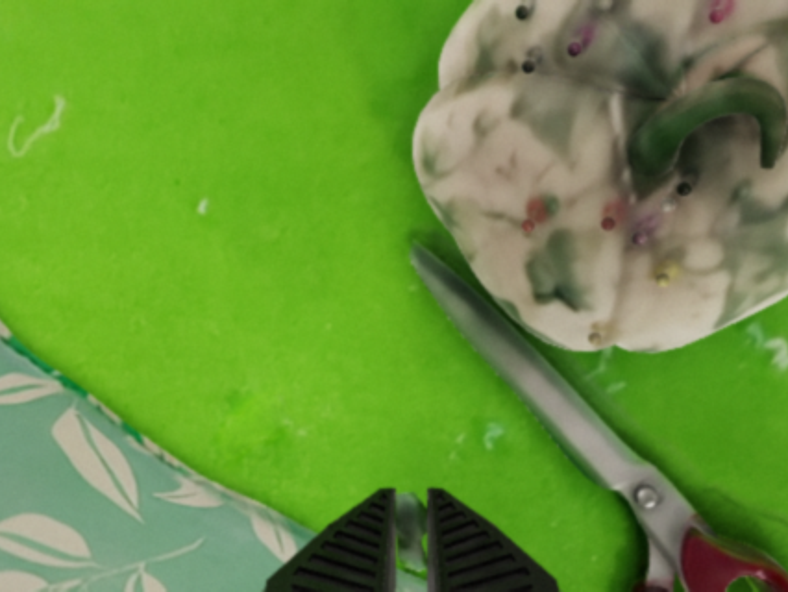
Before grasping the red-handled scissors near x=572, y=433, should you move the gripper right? yes
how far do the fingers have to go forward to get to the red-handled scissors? 50 millimetres
